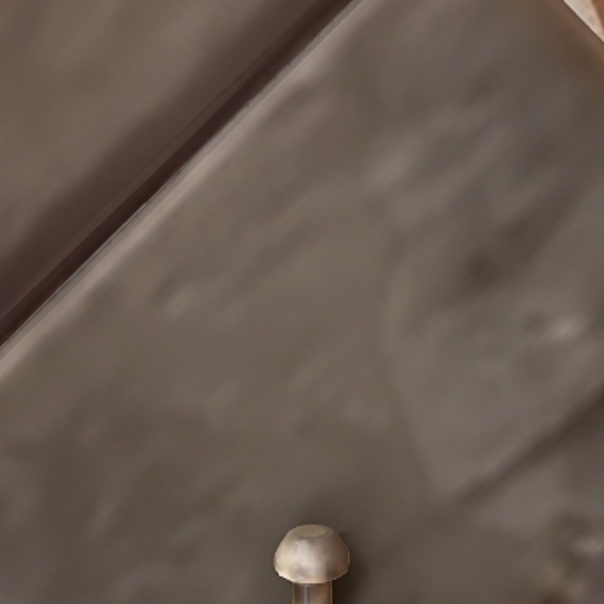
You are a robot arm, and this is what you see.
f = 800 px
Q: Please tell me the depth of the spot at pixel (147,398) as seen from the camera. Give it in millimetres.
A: It's about 104 millimetres away.
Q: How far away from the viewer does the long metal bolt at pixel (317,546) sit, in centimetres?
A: The long metal bolt at pixel (317,546) sits about 9.7 centimetres away.
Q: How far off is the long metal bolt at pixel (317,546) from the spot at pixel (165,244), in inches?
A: Best guess: 1.7 inches.
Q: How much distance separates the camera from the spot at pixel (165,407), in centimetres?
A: It's about 10.4 centimetres away.
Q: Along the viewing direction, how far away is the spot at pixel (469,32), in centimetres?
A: Somewhere near 9.8 centimetres.
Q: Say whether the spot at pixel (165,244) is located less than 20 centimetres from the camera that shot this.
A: Yes
